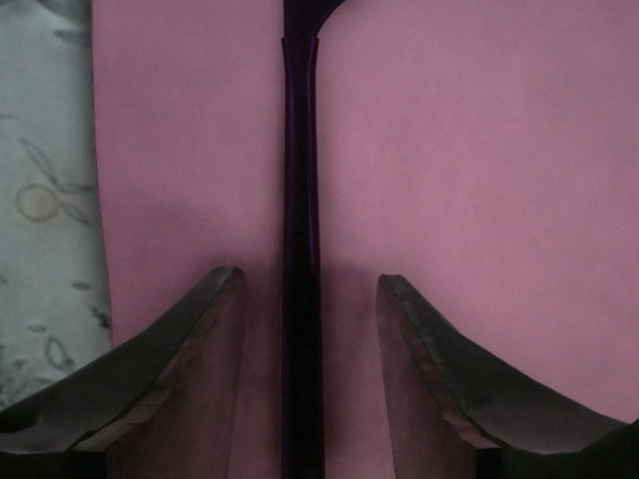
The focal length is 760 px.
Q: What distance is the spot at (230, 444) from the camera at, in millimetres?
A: 136 mm.
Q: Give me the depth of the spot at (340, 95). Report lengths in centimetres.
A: It's 16.2 cm away.
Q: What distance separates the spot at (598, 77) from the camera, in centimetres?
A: Maybe 16.2 cm.
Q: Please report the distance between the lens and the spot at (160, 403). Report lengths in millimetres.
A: It's about 85 mm away.
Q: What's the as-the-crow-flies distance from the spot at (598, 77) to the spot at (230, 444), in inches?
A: My estimate is 4.3 in.
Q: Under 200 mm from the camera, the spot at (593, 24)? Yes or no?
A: yes
